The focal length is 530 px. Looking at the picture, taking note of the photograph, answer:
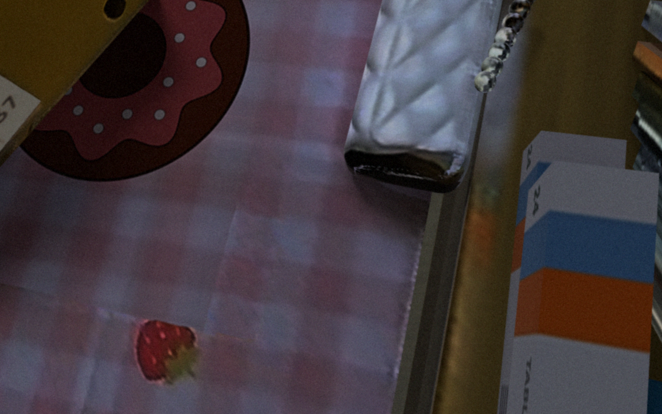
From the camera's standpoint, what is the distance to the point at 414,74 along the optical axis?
0.294 meters

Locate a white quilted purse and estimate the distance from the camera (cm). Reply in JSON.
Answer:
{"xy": [411, 116], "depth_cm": 28.8}

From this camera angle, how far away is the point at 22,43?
0.319m

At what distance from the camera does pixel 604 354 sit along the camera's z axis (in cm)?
18.2

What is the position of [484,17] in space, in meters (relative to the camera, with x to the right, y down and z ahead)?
(0.084, -0.103, 0.290)

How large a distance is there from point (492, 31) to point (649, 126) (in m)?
0.093

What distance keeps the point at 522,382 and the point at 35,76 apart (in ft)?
1.096

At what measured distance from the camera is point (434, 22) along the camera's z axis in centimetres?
30.0

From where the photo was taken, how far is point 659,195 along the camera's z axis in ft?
0.764

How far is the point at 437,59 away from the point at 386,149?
5.8 cm

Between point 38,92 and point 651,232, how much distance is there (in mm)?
357

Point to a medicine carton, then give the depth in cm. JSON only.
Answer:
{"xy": [602, 262], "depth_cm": 18.8}

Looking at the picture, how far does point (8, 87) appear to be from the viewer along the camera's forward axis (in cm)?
32.9

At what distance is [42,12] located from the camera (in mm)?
318

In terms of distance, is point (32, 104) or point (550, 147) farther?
point (32, 104)

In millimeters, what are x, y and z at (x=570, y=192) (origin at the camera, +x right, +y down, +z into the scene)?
(87, -5, 195)

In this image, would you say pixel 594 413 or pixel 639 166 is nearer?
pixel 594 413

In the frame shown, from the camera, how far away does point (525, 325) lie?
206 millimetres

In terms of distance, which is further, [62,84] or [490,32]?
[62,84]
